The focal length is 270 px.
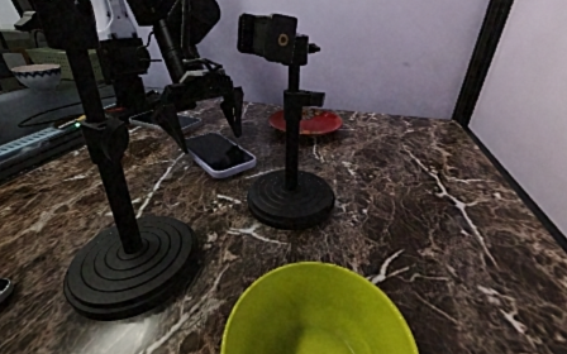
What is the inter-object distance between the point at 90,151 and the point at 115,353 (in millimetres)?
149

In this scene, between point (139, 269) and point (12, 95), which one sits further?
point (12, 95)

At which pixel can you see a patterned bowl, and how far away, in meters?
(39, 77), 0.748 meters

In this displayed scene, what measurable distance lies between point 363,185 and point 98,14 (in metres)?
0.595

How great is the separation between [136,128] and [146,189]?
25.1 cm

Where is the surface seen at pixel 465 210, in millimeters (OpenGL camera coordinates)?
(233, -42, -348)

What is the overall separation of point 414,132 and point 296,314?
483 millimetres

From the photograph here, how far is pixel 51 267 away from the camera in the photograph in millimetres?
271

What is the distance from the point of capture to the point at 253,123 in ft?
1.981

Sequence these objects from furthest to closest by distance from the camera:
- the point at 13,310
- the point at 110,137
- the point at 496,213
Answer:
1. the point at 496,213
2. the point at 13,310
3. the point at 110,137

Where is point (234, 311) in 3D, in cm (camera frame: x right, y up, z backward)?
(-3.1, -8.6, -17.9)

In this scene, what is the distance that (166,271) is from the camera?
24.7 cm

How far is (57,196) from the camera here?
367 millimetres

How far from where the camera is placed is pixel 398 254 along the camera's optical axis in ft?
0.940

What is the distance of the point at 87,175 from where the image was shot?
413 mm

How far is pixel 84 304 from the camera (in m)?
0.224

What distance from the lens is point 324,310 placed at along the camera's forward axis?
0.721 ft

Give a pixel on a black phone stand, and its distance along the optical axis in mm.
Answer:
(105,271), 243 mm

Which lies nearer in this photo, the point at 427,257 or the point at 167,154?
the point at 427,257
